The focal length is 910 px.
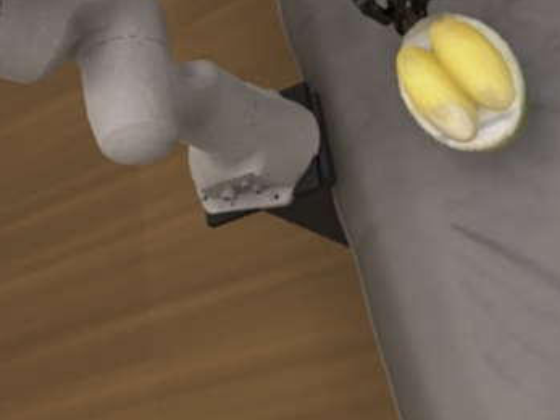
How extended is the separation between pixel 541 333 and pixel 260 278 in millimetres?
966

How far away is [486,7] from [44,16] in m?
0.603

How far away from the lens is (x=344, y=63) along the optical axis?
134.6 cm

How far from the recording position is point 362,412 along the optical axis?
179.6 cm

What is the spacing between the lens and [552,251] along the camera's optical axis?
1.131 m

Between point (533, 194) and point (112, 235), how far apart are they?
1.370 metres

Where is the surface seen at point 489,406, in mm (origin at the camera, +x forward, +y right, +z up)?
(1140, 266, -249)

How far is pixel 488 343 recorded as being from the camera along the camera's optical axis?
1155 millimetres

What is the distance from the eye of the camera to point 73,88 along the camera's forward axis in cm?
252.0

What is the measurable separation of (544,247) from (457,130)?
21.5 centimetres

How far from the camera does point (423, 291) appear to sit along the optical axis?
1216mm

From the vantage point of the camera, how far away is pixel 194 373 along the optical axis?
2051mm

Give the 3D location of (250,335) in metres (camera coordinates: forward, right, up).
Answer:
(1.991, -0.064, -0.275)

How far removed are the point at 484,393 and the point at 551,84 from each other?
40.6cm

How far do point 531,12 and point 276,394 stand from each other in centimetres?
102.8

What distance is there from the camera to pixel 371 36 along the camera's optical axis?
1.329 metres

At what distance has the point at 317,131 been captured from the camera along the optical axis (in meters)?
1.324

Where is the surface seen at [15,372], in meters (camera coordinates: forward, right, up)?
(2.375, -0.692, -0.425)
